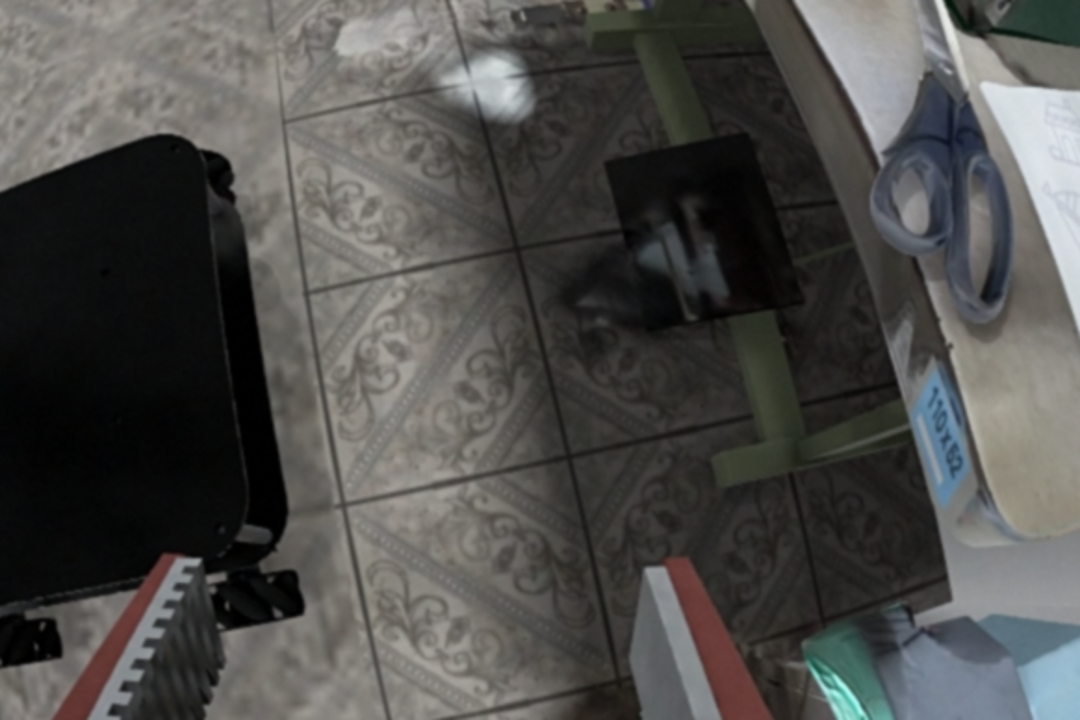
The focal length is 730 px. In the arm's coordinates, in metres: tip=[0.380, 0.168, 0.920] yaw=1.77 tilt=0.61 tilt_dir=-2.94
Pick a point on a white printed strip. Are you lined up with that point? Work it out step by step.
White printed strip: pixel (1073, 225)
Spot straight below the gripper: (469, 570)
Gap right in the image ≈ 0.309 m
Gap up in the image ≈ 0.159 m
Image right, in the arm's axes = (cos(yaw), sin(yaw)) = (cos(1.77), sin(1.77)) = (-0.198, 0.980)
Image up, in the arm's axes = (-sin(yaw), cos(yaw)) = (-0.980, -0.198)
Move = gap right * image right + gap up * image up = 0.309 * (-0.198, 0.980) + 0.159 * (-0.980, -0.198) = (-0.217, 0.271) m
Goal = tip + move = (0.380, 0.168) + (-0.217, 0.271) = (0.163, 0.439) m
Length of the move = sqrt((-0.217)^2 + 0.271^2) = 0.347 m
Lined up (within 0.02 m)? 0.347 >= 0.02, so no
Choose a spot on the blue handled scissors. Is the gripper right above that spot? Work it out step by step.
Blue handled scissors: pixel (956, 130)
Spot straight below the gripper: (469, 570)
Gap right in the image ≈ 0.233 m
Gap up in the image ≈ 0.195 m
Image right, in the arm's axes = (cos(yaw), sin(yaw)) = (cos(1.77), sin(1.77)) = (-0.198, 0.980)
Image up, in the arm's axes = (-sin(yaw), cos(yaw)) = (-0.980, -0.198)
Move = gap right * image right + gap up * image up = 0.233 * (-0.198, 0.980) + 0.195 * (-0.980, -0.198) = (-0.237, 0.190) m
Goal = tip + move = (0.380, 0.168) + (-0.237, 0.190) = (0.143, 0.358) m
Length of the move = sqrt((-0.237)^2 + 0.190^2) = 0.304 m
Lined up (within 0.02 m)? 0.304 >= 0.02, so no
